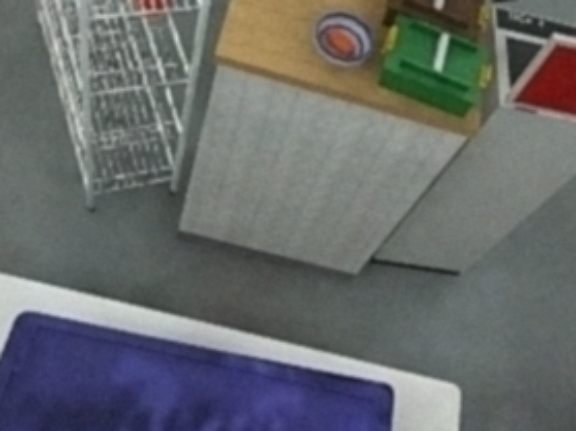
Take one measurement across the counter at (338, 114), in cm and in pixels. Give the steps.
Real size ≈ 54.3 cm
Opposite edges: (212, 83), (462, 145)
Size in pixels = sqrt((462 - 212)^2 + (145 - 83)^2) = 258 px
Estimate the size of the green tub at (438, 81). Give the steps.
Real size ≈ 22.3 cm
Opposite edges: (384, 47), (484, 87)
Size in pixels = sqrt((484 - 384)^2 + (87 - 47)^2) = 108 px
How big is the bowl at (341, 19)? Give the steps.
Real size ≈ 12.0 cm
Opposite edges: (315, 25), (369, 52)
Size in pixels = sqrt((369 - 315)^2 + (52 - 25)^2) = 60 px
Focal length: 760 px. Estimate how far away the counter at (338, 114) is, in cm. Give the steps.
Depth = focal length * real size / size in pixels = 760 * 54.3 / 258 = 160.0 cm
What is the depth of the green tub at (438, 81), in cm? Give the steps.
Depth = focal length * real size / size in pixels = 760 * 22.3 / 108 = 156.9 cm
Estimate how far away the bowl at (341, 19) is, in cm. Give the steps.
Depth = focal length * real size / size in pixels = 760 * 12.0 / 60 = 152.0 cm
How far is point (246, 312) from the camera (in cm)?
221.4
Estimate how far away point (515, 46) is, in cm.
177.4
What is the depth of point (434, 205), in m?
2.050
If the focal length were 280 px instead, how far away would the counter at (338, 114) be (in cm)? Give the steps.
Depth = focal length * real size / size in pixels = 280 * 54.3 / 258 = 58.9 cm
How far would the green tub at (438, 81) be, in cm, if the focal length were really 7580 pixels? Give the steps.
Depth = focal length * real size / size in pixels = 7580 * 22.3 / 108 = 1565.1 cm
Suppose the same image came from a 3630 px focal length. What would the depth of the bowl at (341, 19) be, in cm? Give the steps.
Depth = focal length * real size / size in pixels = 3630 * 12.0 / 60 = 726.0 cm
